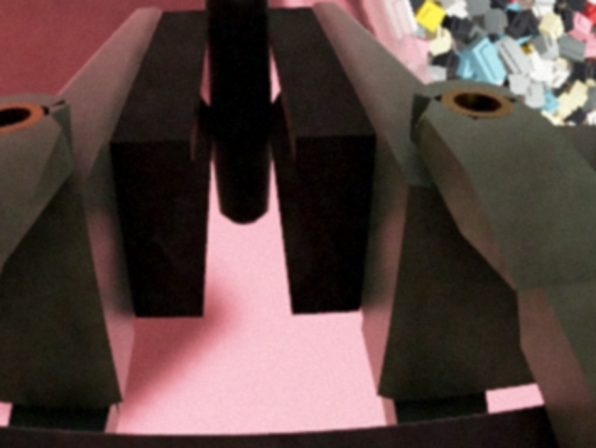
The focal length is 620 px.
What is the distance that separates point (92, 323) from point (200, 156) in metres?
0.041

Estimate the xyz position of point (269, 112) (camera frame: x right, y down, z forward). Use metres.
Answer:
(-0.005, -0.019, 0.102)

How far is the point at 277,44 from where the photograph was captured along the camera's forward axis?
0.079 meters

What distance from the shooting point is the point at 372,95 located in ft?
0.202

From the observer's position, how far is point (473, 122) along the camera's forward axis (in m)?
0.044

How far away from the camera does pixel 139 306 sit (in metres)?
0.065

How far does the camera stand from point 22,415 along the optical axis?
0.055m

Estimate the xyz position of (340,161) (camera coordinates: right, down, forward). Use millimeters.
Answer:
(4, -6, 57)

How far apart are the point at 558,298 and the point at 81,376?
0.042 m

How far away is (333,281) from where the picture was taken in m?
0.065

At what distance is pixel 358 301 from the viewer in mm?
67

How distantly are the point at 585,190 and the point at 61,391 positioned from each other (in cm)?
4.7

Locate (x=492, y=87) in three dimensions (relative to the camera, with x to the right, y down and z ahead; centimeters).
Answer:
(1.7, -1.1, 5.1)

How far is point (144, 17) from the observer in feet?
0.289

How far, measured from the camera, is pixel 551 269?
3.2 cm

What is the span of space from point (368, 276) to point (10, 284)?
3.4 cm
